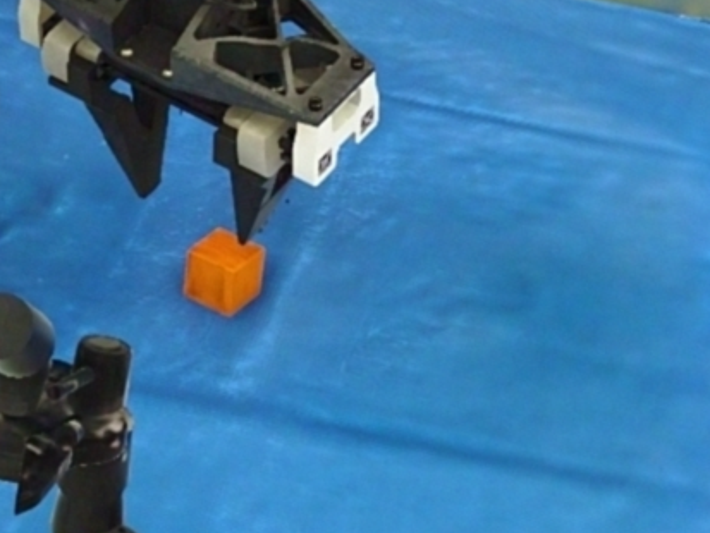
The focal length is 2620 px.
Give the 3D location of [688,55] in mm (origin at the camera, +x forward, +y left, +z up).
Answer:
(1419, -181, 114)

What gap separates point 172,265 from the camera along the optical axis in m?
1.197

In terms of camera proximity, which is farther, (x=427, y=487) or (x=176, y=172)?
(x=176, y=172)

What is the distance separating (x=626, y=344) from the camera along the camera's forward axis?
1.187 metres

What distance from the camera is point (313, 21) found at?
1.058 metres

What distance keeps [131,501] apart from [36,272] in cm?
16.3

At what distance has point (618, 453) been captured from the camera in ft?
3.674

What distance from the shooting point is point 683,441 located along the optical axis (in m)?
1.132

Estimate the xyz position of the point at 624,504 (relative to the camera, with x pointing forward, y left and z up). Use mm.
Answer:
(1091, -112, -99)

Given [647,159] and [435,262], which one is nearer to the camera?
[435,262]

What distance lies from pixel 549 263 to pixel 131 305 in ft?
0.666

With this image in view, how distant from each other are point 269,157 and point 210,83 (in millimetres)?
39

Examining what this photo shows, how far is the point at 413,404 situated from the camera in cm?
113.1

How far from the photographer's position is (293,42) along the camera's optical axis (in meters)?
1.039

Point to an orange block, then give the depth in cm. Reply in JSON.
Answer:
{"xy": [219, 284], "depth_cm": 116.3}

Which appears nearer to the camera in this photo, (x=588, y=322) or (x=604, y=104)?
(x=588, y=322)

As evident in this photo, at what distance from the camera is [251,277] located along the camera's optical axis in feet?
3.846

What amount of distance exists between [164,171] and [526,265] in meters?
0.181
